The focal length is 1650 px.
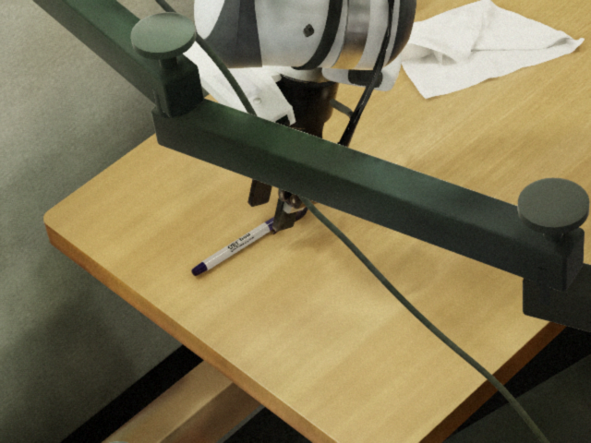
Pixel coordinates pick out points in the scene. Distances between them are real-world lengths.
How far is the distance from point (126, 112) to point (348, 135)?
1.823 ft

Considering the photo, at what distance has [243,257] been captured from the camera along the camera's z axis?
1612 mm

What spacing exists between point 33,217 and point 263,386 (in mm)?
426

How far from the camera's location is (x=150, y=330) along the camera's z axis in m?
2.037

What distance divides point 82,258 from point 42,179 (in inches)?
6.77

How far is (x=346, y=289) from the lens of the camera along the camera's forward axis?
1.571 meters

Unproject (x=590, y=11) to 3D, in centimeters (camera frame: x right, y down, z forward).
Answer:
(32.6, -23.2, 182.0)

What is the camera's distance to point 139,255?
5.334 feet

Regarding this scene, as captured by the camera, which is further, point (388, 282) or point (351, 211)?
point (388, 282)

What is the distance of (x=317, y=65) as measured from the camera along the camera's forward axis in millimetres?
1360

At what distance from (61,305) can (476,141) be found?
53.1 cm

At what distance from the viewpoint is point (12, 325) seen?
1.853 m

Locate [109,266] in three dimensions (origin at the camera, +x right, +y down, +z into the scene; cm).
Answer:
(-18.3, 4.4, 161.9)

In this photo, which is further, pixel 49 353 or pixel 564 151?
pixel 49 353

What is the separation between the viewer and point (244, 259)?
5.280 ft

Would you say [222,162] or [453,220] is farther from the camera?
[222,162]

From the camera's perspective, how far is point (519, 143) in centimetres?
168.7
